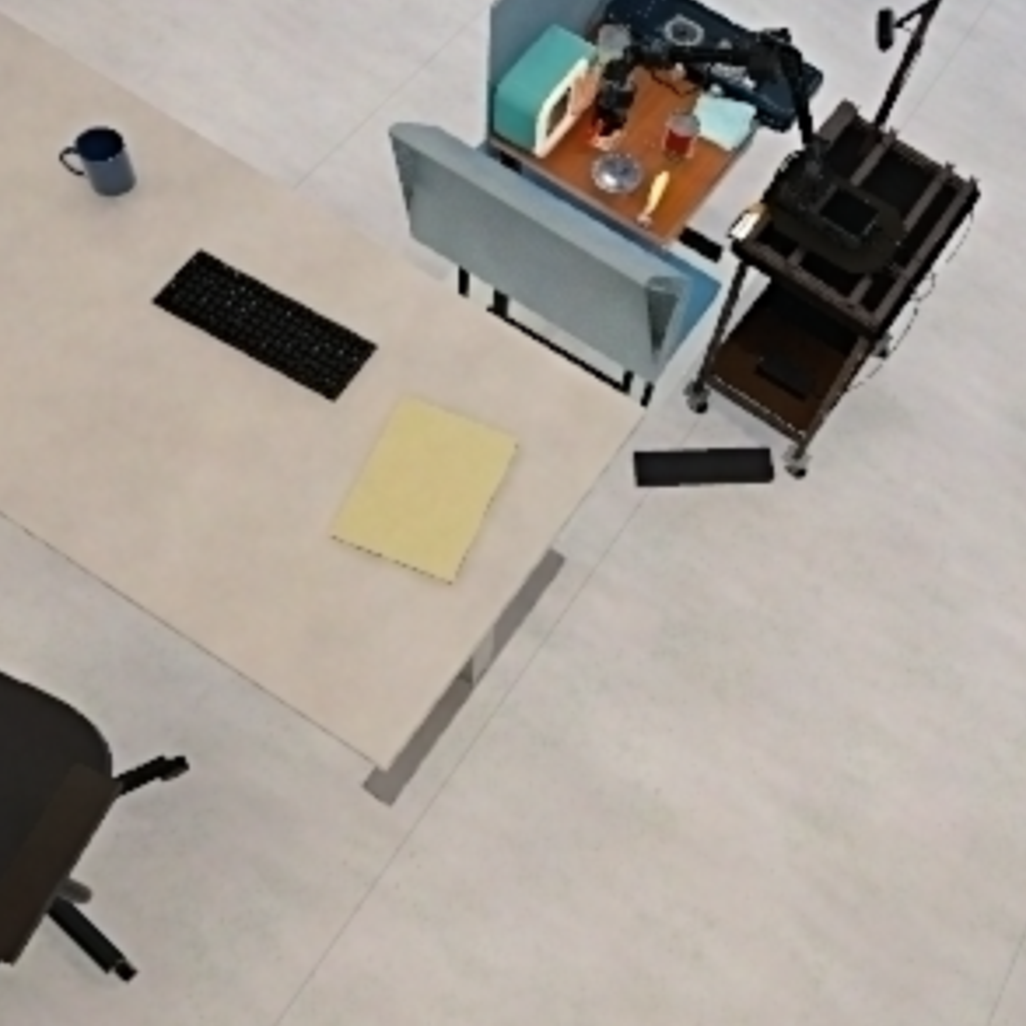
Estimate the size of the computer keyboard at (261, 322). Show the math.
Actual size ≈ 35.6 cm
Edges: (175, 275), (356, 374)
Size in pixels = √((356 - 175)² + (374 - 275)²) = 206 px
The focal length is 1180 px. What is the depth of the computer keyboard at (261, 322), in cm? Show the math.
Distance from the camera = focal length · actual size / size in pixels = 1180 · 35.6 / 206 = 203.9 cm
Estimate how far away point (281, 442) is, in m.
1.93
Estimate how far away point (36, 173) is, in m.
2.07
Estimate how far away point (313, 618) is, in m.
1.81
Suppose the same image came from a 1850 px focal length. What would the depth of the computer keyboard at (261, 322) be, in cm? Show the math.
Distance from the camera = focal length · actual size / size in pixels = 1850 · 35.6 / 206 = 319.7 cm
